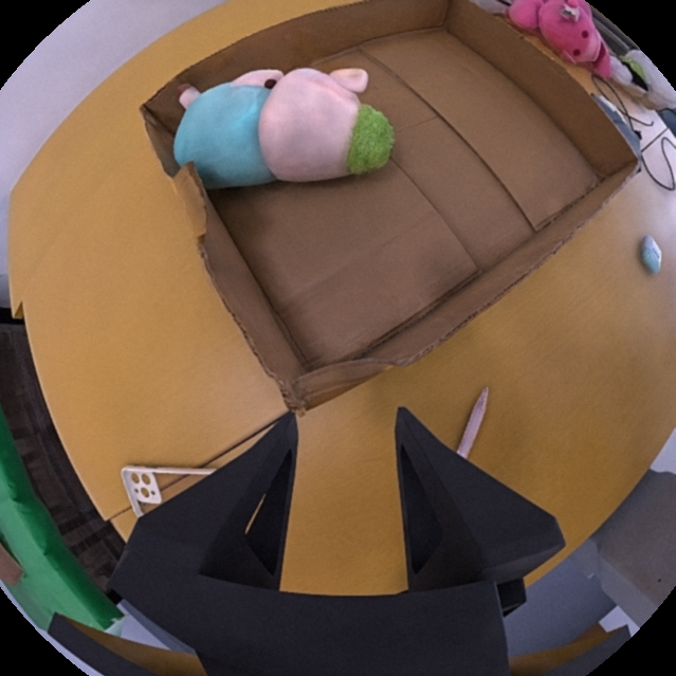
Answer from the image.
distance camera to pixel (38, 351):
274 millimetres
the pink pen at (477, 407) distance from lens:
231 millimetres
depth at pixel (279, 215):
247 millimetres
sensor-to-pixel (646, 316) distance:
226 millimetres
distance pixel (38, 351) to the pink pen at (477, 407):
590 millimetres
